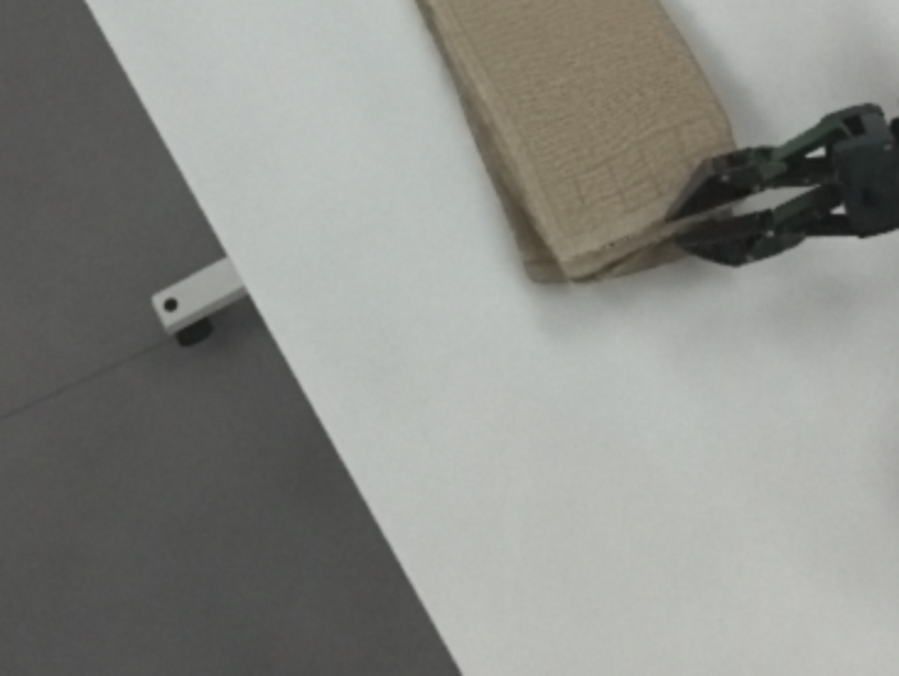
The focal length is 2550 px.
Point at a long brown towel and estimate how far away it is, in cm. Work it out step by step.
Position in the image: (553, 38)
Endpoints: (464, 111), (672, 23)
Span in pixels = √((672 − 464)² + (111 − 23)²) = 226 px
True span ≈ 17.7 cm
Depth = focal length × true span ÷ span in pixels = 2550 × 17.7 ÷ 226 = 199.7 cm
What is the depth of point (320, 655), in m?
2.630
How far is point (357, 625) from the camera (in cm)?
264.3
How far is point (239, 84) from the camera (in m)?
2.046
